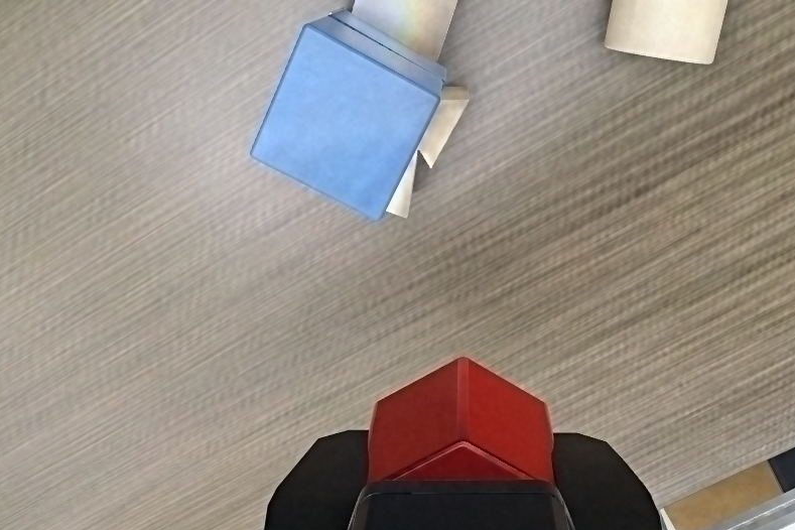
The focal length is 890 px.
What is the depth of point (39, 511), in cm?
32.8
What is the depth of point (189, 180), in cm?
27.8
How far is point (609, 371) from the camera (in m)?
0.31
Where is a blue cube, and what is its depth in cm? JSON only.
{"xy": [377, 113], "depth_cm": 18.1}
